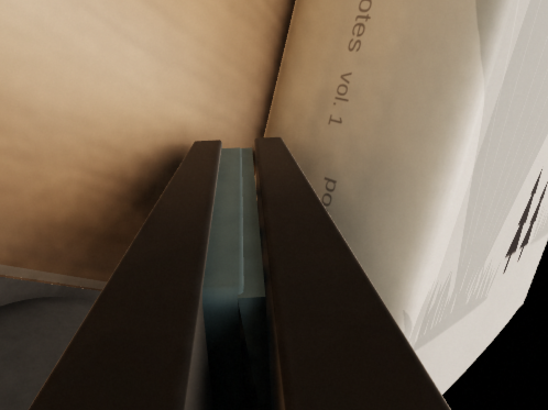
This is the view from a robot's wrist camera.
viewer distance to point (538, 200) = 12.6 cm
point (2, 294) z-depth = 22.5 cm
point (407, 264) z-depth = 6.9 cm
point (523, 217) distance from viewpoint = 11.5 cm
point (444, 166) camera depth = 6.5 cm
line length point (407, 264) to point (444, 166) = 1.6 cm
